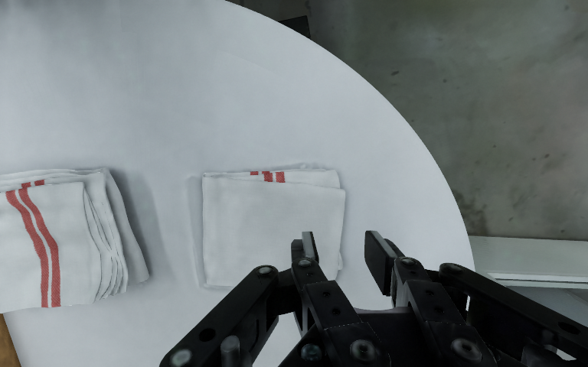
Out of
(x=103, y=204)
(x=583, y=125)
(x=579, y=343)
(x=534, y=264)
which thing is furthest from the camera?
(x=583, y=125)

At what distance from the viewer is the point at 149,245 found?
1.079 ft

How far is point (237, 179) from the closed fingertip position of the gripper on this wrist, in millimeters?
174

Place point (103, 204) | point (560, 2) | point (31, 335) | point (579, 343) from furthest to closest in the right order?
point (560, 2)
point (31, 335)
point (103, 204)
point (579, 343)

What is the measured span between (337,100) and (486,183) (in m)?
1.092

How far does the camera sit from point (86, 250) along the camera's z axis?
11.53 inches

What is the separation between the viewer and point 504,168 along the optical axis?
1.073 m

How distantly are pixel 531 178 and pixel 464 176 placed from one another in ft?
0.936

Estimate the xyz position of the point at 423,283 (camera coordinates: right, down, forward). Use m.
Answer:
(0.048, 0.037, 0.097)

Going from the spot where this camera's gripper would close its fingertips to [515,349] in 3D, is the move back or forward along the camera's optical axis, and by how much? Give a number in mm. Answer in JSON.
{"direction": "back", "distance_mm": 77}

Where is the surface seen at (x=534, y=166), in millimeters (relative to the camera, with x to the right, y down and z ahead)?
(991, -71, 1073)

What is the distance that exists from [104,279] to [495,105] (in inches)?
51.60

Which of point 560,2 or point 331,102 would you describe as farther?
point 560,2

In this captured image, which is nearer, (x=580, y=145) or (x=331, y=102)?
(x=331, y=102)

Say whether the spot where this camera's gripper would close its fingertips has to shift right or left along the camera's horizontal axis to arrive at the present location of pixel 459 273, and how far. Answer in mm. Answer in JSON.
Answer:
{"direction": "right", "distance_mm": 43}

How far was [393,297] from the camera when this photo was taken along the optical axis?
0.405 feet

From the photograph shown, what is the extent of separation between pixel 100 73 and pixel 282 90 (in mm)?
202

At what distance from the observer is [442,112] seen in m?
1.024

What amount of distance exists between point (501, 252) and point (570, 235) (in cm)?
48.1

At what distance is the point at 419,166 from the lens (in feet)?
1.037

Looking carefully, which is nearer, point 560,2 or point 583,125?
point 560,2

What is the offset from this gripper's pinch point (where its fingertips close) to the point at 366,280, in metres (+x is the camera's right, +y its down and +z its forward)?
(0.068, 0.089, 0.178)

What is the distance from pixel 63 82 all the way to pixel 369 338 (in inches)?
15.21

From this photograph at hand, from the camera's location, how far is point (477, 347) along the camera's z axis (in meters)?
0.066

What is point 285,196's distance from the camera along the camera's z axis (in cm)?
31.3

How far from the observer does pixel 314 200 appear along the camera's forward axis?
314 millimetres

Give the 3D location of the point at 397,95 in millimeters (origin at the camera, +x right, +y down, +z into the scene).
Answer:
(403, -341, 1009)
